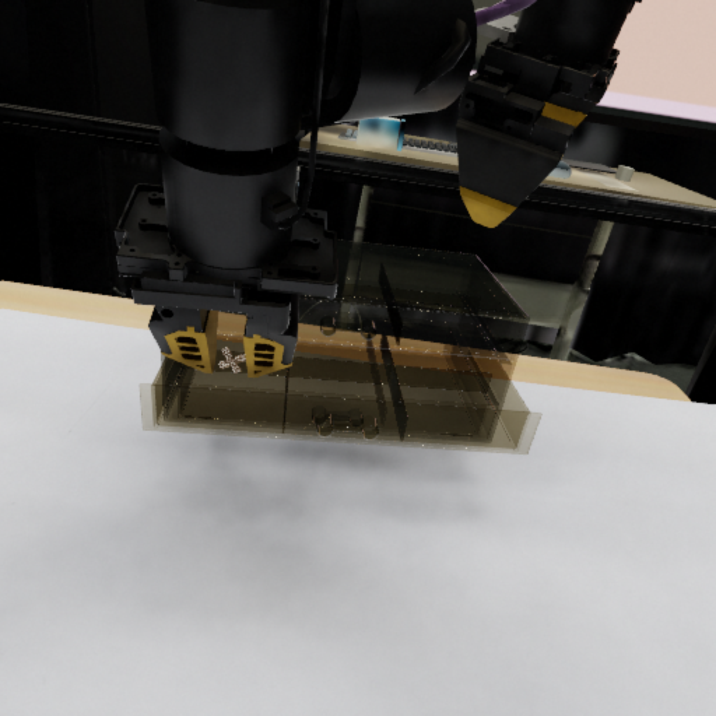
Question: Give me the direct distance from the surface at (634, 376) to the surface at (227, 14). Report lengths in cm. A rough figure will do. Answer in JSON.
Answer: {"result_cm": 54}

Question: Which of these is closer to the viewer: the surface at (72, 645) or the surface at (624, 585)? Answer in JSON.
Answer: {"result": "surface at (72, 645)"}

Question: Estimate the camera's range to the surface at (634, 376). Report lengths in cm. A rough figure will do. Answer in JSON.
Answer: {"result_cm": 58}

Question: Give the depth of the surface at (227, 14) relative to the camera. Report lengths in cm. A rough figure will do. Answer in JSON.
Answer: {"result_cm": 17}

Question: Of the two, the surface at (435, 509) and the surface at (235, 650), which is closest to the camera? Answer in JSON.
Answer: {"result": "surface at (235, 650)"}

